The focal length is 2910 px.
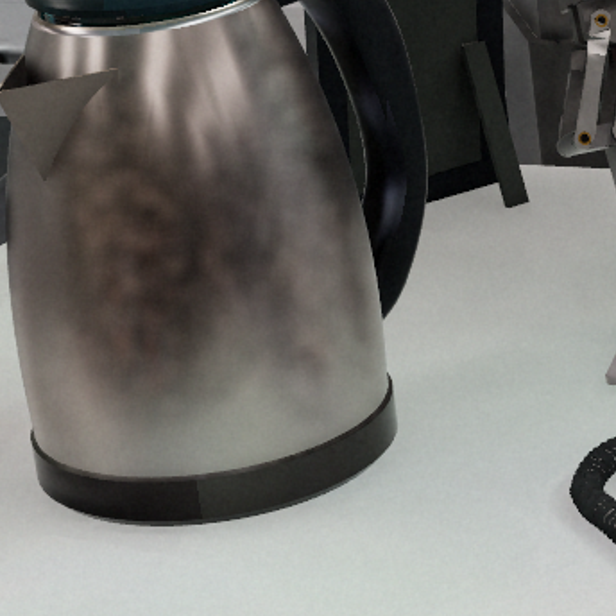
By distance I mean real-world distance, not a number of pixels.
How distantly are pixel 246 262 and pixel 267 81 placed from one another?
73mm

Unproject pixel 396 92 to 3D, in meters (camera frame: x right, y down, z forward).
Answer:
(0.039, -0.095, 1.285)

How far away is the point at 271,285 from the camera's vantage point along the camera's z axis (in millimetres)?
1164

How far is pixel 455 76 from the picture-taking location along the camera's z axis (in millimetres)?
1535

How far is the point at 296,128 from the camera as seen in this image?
3.844 ft

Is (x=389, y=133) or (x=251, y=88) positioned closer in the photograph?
(x=251, y=88)

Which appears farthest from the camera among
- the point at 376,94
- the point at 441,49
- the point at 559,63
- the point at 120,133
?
the point at 559,63

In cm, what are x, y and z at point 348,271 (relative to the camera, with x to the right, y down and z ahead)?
(1.7, -1.5, 119.3)

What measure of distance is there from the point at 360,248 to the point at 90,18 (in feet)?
0.490

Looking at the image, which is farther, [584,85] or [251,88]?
[584,85]

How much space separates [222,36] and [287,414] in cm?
15.5

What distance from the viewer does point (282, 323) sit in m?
1.169

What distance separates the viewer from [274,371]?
1173mm

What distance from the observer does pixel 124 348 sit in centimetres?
116.6

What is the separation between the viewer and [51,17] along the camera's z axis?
1.179 m

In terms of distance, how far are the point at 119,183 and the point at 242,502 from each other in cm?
14.1

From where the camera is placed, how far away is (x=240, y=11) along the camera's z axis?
3.815 ft
